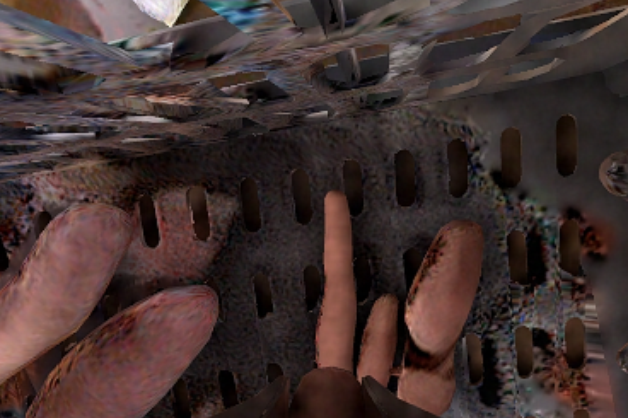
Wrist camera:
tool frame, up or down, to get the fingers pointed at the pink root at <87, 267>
up
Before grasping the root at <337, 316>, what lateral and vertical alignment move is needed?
right: 0.3 cm / up: 1.8 cm
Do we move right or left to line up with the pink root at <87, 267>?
left
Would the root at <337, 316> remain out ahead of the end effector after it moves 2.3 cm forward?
yes
